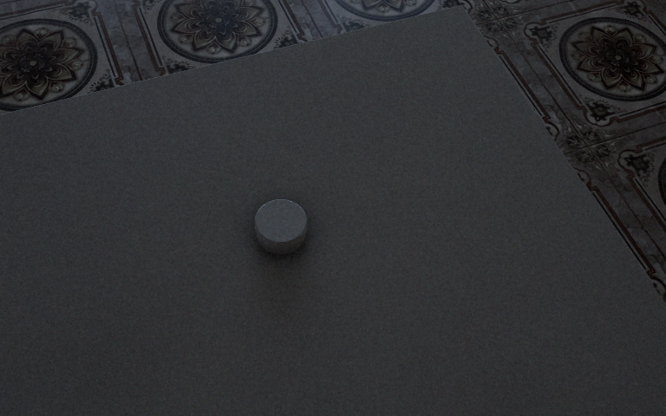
In camera coordinates, the surface at [377, 55] has a depth of 23.0 in.
Along the camera's viewing axis, the surface at [182, 389] is 16.9 in out.
The surface at [111, 45] has a depth from the camera of 63.2 in.
The scene depth at the surface at [578, 165] is 58.9 in.
Looking through the camera, the surface at [483, 10] is about 68.2 in away.
In camera coordinates, the surface at [362, 280] has a depth of 18.7 in.
The distance between the camera and the surface at [244, 221] comes out to 19.4 in.
